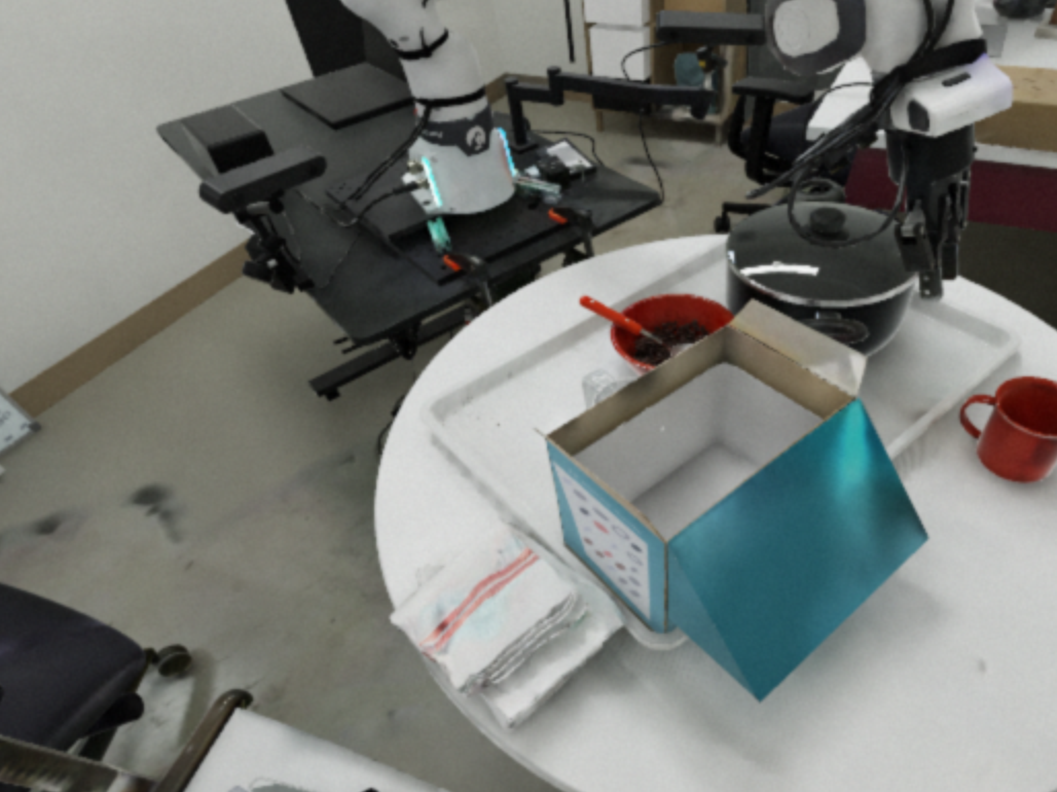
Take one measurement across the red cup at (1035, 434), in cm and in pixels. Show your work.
Actual span ≈ 10.5 cm
Edges: (1008, 380), (1052, 469)
Span in the image = √((1052 − 1008)² + (469 − 380)²) = 99 px
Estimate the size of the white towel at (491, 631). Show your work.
Actual span ≈ 14.8 cm
Edges: (444, 674), (566, 565)
Span in the image = √((566 − 444)² + (674 − 565)²) = 164 px
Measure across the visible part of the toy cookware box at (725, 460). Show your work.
Actual span ≈ 28.5 cm
Edges: (642, 374), (862, 602)
Span in the image = √((862 − 642)² + (602 − 374)²) = 317 px
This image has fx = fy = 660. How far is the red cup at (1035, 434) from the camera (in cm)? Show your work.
Depth = focal length × actual span ÷ span in the image = 660 × 10.5 ÷ 99 = 70.0 cm
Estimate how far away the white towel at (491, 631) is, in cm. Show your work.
Depth = focal length × actual span ÷ span in the image = 660 × 14.8 ÷ 164 = 59.6 cm
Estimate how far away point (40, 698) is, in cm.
85.7
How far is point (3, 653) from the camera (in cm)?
93.0
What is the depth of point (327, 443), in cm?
190.4
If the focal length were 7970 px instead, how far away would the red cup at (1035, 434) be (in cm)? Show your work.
Depth = focal length × actual span ÷ span in the image = 7970 × 10.5 ÷ 99 = 845.3 cm
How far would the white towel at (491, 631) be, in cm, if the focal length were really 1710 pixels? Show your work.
Depth = focal length × actual span ÷ span in the image = 1710 × 14.8 ÷ 164 = 154.3 cm
